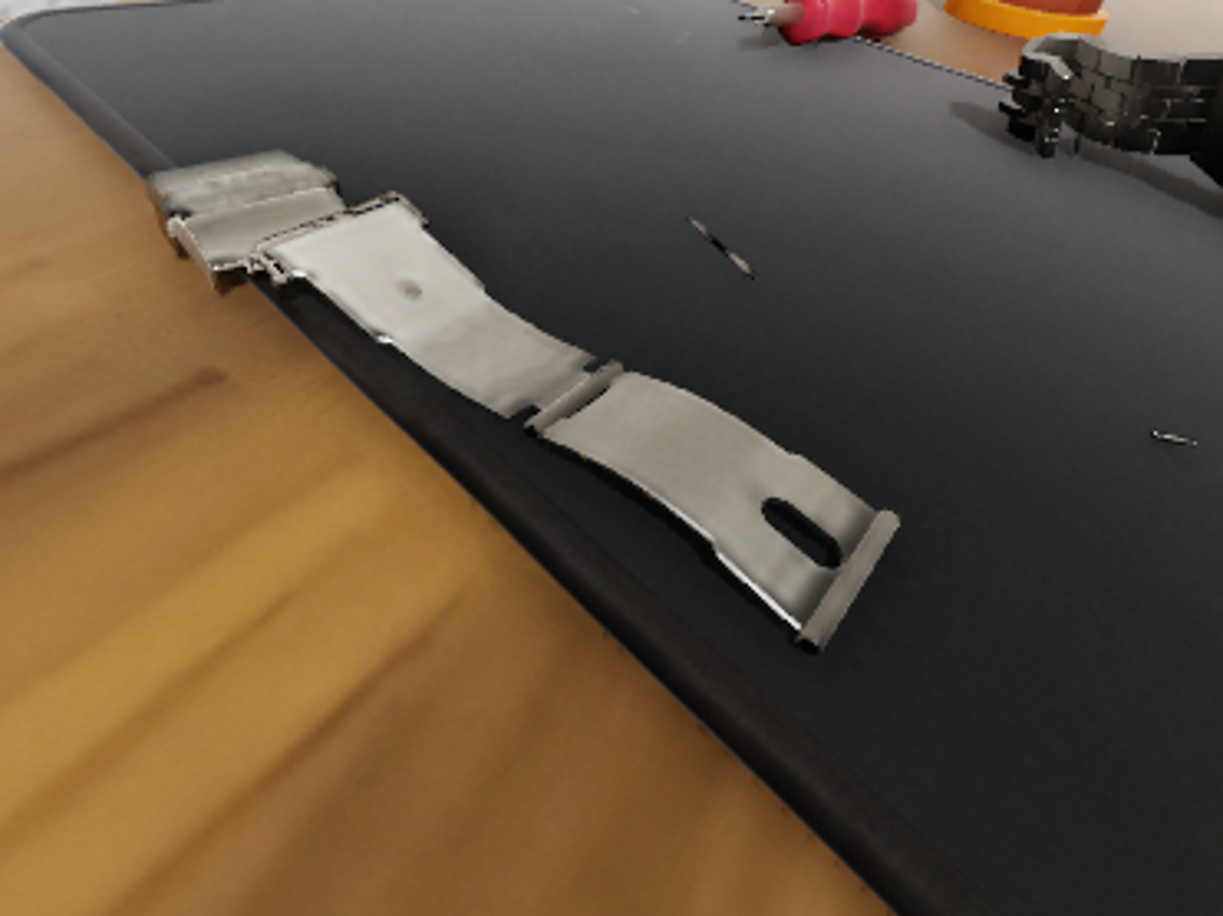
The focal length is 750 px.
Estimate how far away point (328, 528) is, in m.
0.074
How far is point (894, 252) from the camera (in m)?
0.126
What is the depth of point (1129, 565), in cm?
7.7
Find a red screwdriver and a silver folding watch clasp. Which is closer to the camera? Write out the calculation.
Red screwdriver: at (809, 8), depth ≈ 21.1 cm
Silver folding watch clasp: at (647, 453), depth ≈ 7.5 cm
Comparison: 7.5 < 21.1
Closer: silver folding watch clasp
